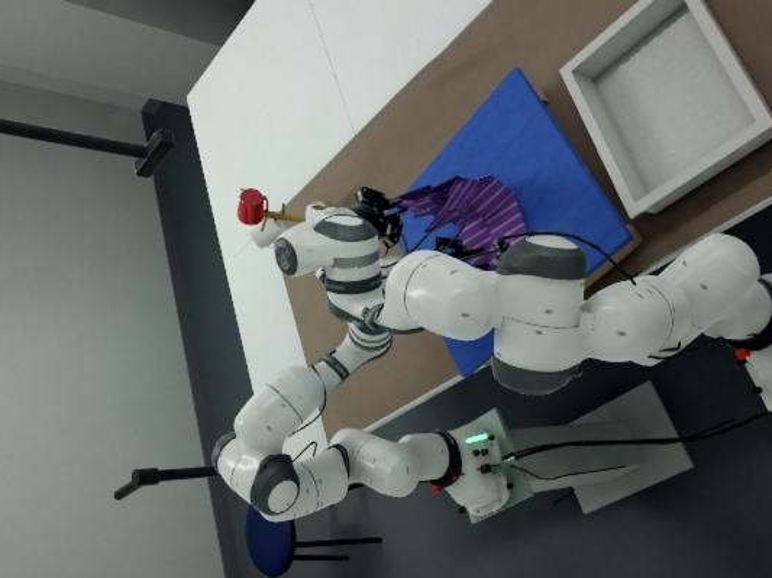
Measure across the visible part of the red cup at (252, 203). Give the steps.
True size ≈ 10.5 cm
Edge pixels: (252, 188), (252, 225)
Apparent size = 225 - 188 = 37 px
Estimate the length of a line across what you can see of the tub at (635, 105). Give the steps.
True size ≈ 36.8 cm
Edge pixels: (614, 21), (709, 179)
Apparent size = sqrt((709 - 614)^2 + (179 - 21)^2) = 184 px
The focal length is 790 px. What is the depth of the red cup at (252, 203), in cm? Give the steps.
Depth = focal length * true size / apparent size = 790 * 10.5 / 37 = 224.2 cm
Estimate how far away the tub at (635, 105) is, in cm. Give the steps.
Depth = focal length * true size / apparent size = 790 * 36.8 / 184 = 158.0 cm
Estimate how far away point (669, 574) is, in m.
2.263
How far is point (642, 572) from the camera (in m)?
2.328
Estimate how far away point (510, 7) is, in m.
1.883
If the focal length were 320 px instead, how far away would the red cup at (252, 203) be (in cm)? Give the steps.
Depth = focal length * true size / apparent size = 320 * 10.5 / 37 = 90.8 cm
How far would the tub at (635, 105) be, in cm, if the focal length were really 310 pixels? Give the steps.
Depth = focal length * true size / apparent size = 310 * 36.8 / 184 = 62.0 cm
